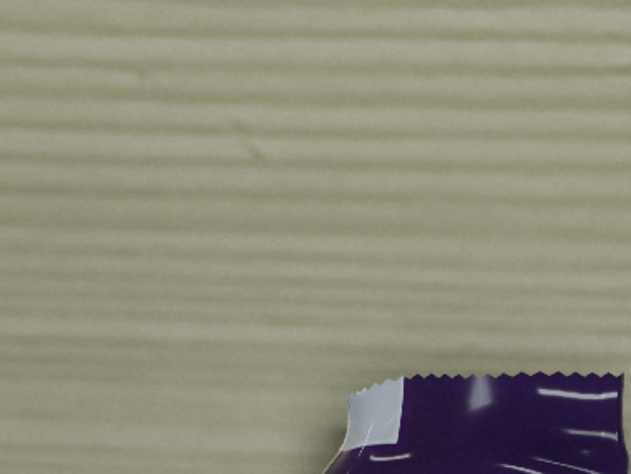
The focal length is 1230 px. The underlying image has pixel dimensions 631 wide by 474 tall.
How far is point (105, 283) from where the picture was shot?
0.206 meters

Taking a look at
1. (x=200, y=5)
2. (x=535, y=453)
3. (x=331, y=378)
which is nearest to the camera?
(x=535, y=453)

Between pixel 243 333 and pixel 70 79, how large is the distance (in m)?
0.058

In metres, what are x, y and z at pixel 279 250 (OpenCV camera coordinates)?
(-0.006, 0.002, 0.206)

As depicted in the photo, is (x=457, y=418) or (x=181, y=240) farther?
(x=181, y=240)

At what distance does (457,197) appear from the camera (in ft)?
0.679

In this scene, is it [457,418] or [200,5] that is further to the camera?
[200,5]

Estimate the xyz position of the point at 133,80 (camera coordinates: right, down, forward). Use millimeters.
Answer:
(-32, -28, 220)

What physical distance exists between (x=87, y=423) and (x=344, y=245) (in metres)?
0.050

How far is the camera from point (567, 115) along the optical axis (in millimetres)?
211

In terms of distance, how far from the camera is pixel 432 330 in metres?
0.198

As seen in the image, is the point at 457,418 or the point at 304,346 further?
the point at 304,346

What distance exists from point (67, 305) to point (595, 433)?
3.53 inches

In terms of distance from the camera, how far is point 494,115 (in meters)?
0.212

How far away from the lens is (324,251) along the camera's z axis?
8.06 inches

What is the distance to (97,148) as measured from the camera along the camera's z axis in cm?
21.5

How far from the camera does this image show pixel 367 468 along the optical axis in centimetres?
17.4

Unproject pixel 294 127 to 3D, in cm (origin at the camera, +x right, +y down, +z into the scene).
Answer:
(-0.4, -1.9, 21.4)

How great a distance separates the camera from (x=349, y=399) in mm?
180

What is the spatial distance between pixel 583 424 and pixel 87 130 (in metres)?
0.102

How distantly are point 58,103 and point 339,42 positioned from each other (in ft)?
0.166

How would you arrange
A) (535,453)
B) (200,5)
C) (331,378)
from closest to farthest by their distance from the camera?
1. (535,453)
2. (331,378)
3. (200,5)

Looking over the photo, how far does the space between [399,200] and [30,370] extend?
0.217ft
